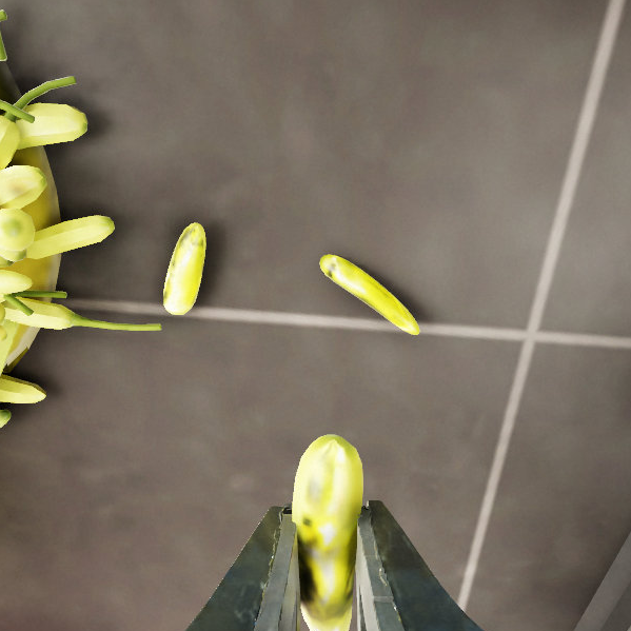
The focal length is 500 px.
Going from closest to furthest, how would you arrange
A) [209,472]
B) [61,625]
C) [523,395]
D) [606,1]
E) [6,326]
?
[606,1]
[6,326]
[523,395]
[209,472]
[61,625]

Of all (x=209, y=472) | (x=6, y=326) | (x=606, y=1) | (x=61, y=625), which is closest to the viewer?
(x=606, y=1)

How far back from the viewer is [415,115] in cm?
16.8

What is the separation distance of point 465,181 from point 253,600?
0.502ft

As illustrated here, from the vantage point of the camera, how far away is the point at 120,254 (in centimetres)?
19.0

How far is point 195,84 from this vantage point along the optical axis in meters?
0.167

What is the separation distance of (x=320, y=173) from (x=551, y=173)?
80 mm

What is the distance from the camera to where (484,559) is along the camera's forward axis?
0.804 ft

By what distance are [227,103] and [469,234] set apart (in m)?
0.096

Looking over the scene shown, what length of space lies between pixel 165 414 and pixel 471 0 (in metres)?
0.190

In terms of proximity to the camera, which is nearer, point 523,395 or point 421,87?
point 421,87

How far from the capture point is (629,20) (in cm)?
15.6

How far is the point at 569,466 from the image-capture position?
0.222 m

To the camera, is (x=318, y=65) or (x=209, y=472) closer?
(x=318, y=65)

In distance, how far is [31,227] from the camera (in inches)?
5.45

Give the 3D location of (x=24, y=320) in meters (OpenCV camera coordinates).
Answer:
(-0.105, 0.002, 0.183)

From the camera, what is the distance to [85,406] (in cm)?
21.7

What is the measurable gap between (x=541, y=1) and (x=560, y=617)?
27.9cm

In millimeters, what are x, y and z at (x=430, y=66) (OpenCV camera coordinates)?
(37, -80, 162)

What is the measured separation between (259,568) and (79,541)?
22.4cm

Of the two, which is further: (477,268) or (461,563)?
(461,563)

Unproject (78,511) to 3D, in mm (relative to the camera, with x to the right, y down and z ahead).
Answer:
(-113, 93, 241)

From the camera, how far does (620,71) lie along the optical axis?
0.528 feet
